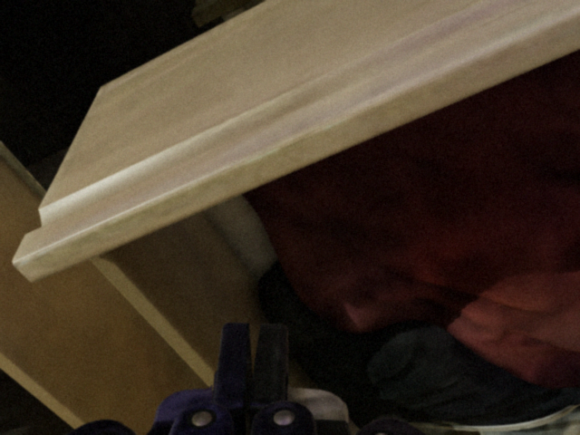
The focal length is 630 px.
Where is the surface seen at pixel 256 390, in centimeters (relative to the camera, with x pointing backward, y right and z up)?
(-13.2, -0.7, -3.6)

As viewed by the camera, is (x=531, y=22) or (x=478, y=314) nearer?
(x=531, y=22)

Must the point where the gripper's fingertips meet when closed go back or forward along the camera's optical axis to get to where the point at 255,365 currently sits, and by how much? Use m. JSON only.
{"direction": "back", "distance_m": 0.026}

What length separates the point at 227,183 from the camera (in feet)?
0.96

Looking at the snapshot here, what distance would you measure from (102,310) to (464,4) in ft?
1.26

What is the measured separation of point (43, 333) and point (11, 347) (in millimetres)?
35

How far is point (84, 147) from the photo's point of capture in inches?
15.70

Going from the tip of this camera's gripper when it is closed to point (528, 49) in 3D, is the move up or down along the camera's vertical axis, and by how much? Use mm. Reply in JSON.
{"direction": "up", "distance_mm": 103}

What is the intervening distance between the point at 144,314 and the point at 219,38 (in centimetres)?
19.2

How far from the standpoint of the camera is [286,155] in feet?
0.93

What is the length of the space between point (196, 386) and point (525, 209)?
1.225 ft

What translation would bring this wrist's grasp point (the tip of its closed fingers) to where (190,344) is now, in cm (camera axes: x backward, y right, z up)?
(-25.4, -5.7, -4.9)

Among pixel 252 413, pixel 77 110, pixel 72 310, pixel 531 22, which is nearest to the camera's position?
pixel 252 413

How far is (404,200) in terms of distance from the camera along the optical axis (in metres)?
0.45

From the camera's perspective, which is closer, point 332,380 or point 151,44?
point 332,380

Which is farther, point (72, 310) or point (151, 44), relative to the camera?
point (151, 44)

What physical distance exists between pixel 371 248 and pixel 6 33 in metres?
0.81

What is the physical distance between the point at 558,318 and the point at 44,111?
932 mm

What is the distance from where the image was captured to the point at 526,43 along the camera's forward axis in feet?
0.83

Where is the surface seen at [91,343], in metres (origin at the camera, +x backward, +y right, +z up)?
(-0.506, -0.159, -0.101)

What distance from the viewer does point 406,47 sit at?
29.7cm

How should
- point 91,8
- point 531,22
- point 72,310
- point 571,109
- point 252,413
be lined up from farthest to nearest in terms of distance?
point 91,8 → point 72,310 → point 571,109 → point 531,22 → point 252,413

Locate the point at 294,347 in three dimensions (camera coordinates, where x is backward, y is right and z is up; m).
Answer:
(-0.547, 0.004, -0.113)

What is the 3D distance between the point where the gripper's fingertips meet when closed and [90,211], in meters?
0.19

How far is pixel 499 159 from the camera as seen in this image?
0.42 meters

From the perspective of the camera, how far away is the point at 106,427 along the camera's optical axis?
11.9 cm

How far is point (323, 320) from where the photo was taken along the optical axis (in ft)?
1.71
